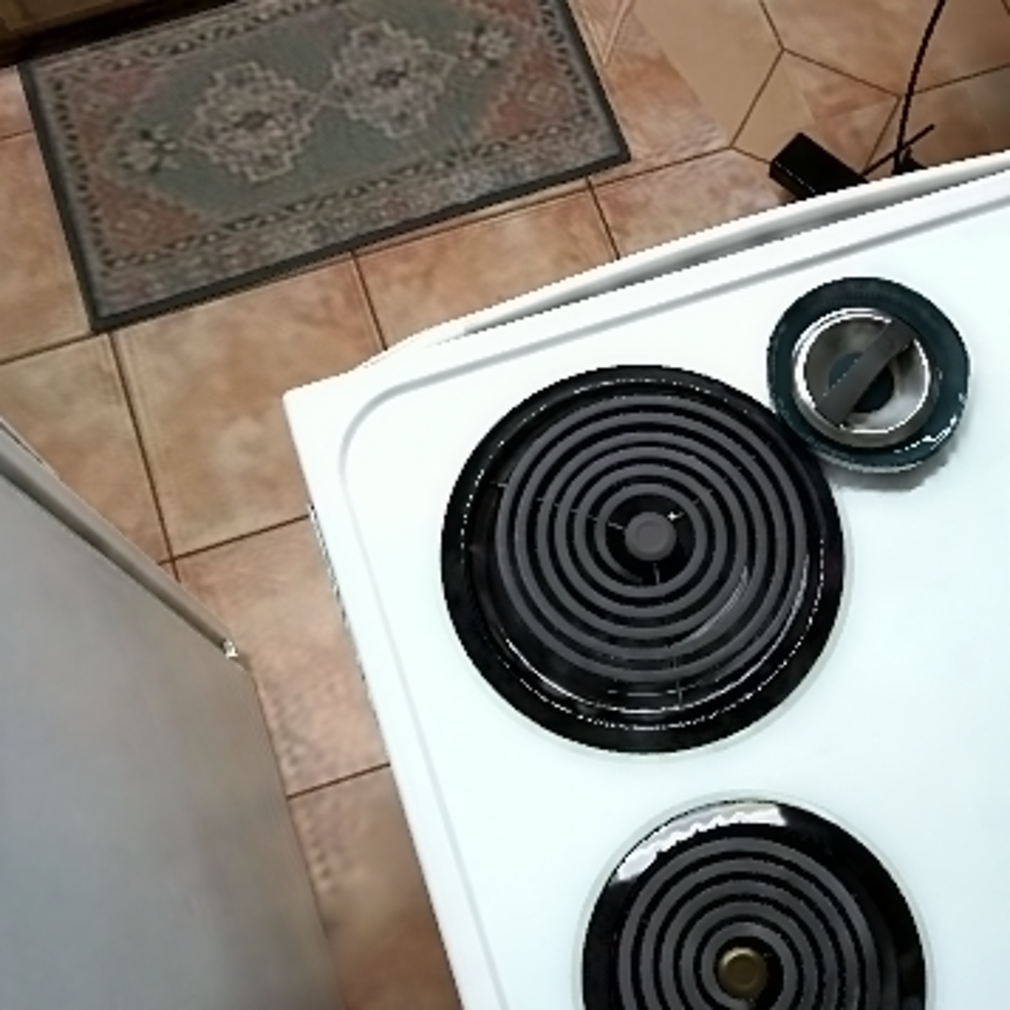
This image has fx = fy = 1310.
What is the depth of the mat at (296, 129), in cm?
190.6
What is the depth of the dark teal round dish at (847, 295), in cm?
82.6
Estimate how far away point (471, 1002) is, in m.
0.724
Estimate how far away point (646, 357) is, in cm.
84.6
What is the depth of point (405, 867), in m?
1.614
